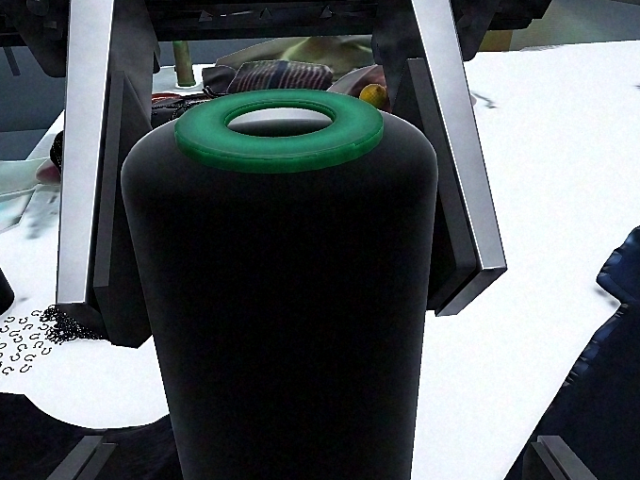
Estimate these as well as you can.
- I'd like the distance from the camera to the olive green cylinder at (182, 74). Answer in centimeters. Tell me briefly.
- In camera coordinates, the olive green cylinder at (182, 74) has a depth of 109.4 centimeters.
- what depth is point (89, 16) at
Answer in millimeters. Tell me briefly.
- From the viewpoint of this photo, point (89, 16) is 83 millimeters away.
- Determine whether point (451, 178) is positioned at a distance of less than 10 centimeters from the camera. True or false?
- true
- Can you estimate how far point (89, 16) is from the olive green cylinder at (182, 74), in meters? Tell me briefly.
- The 3D distance between the olive green cylinder at (182, 74) and point (89, 16) comes to 1.102 meters.
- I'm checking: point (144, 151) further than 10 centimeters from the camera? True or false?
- false
